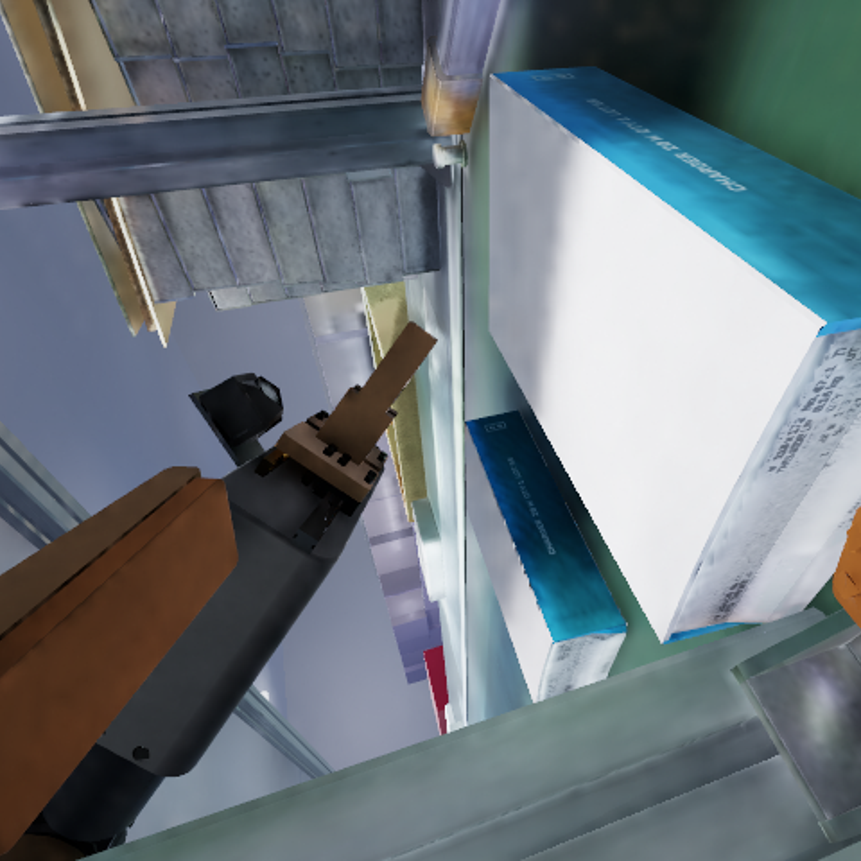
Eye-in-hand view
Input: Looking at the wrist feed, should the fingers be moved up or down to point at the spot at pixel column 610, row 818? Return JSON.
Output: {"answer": "down"}
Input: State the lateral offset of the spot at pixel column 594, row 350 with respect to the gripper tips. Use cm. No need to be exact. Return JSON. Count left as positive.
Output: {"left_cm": -2}
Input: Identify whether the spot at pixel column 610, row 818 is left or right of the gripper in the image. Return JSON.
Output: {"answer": "right"}
